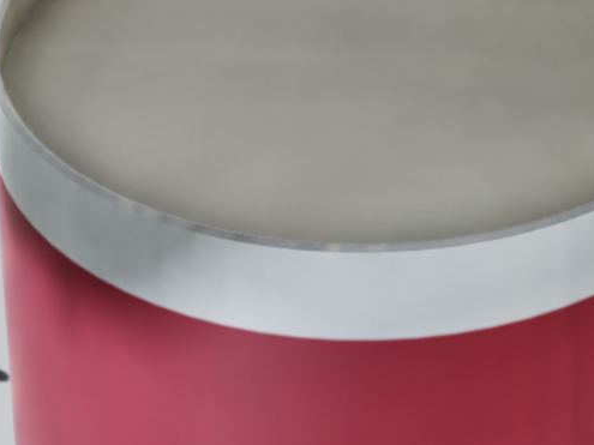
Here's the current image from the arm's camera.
I want to know how far the red paper cup at <520, 128> is from the camera. Answer in inches. Answer: 4.7
closer one? the surface at <21, 383> / the surface at <553, 239> Answer: surface at <553, 239>
Find the distance between the surface at <411, 38> and the camera. Answer in inches. Answer: 5.1
If I'm looking through this camera, how far away is the surface at <4, 106>? Answer in inches. Answer: 4.6
the depth at the surface at <72, 202>? Answer in inches. Answer: 4.3
distance from camera to the surface at <283, 394>? Answer in inches. Answer: 4.3
Is the surface at <73, 70> out past 2.2 inches from the camera? Answer: Yes
